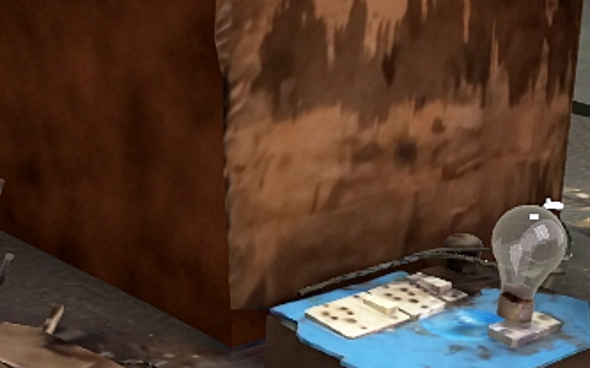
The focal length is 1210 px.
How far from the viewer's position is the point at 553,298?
99.1 centimetres

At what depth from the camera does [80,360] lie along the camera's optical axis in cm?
88.5

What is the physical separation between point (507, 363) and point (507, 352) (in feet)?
0.058

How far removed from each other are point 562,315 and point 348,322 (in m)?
0.170

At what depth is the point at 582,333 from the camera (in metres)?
0.924

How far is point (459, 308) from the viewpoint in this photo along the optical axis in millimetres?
962

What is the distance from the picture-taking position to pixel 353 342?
0.894 m

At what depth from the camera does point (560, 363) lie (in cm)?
89.3

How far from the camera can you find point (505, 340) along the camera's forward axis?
899 mm

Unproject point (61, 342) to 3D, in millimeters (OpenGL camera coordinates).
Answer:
(-173, -118, -906)

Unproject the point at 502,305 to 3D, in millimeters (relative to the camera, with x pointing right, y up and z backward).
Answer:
(157, -92, -911)

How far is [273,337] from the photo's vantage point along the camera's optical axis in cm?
94.1

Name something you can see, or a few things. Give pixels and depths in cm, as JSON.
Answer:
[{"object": "blue-topped rectangular block", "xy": [348, 347], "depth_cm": 88.4}]
